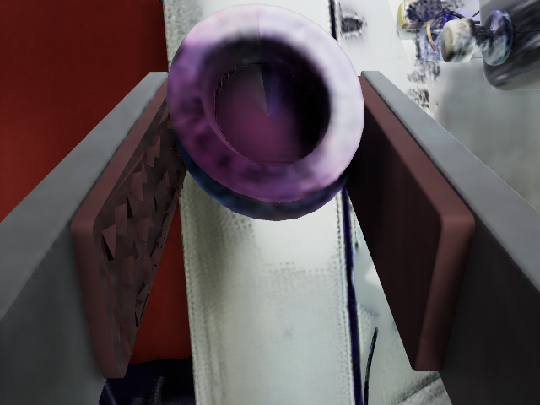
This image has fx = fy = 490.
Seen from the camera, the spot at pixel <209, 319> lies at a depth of 12.2 in.
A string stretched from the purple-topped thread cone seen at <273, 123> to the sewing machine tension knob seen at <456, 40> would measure 6.3 in.
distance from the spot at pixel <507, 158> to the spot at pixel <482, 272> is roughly 11.8 in
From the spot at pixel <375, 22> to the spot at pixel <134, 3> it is 19.8 in.
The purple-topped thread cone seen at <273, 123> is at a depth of 2.7 in.
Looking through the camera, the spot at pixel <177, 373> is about 26.0 in away.
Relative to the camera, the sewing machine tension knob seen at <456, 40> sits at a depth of 7.9 in.
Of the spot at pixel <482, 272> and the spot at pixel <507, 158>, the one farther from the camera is the spot at pixel <507, 158>.
